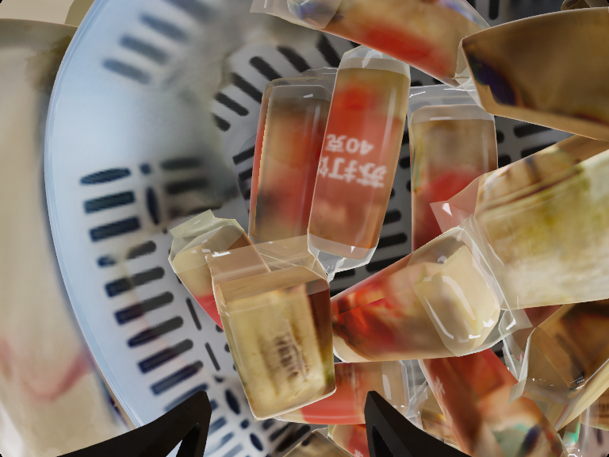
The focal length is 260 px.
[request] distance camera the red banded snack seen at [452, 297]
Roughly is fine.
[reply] About 2 inches.
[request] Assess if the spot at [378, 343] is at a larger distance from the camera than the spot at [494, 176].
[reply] Yes
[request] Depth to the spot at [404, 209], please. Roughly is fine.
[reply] I'd estimate 5 inches.
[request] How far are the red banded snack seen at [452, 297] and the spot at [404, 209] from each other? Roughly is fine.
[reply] The distance is about 3 inches.
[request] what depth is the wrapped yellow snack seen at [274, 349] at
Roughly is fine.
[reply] I'd estimate 4 inches.
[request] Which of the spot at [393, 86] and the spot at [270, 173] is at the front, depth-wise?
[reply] The nearer one is the spot at [393, 86].
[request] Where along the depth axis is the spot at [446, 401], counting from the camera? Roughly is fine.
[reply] About 3 inches.
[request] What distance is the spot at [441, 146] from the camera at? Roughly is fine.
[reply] Roughly 3 inches.
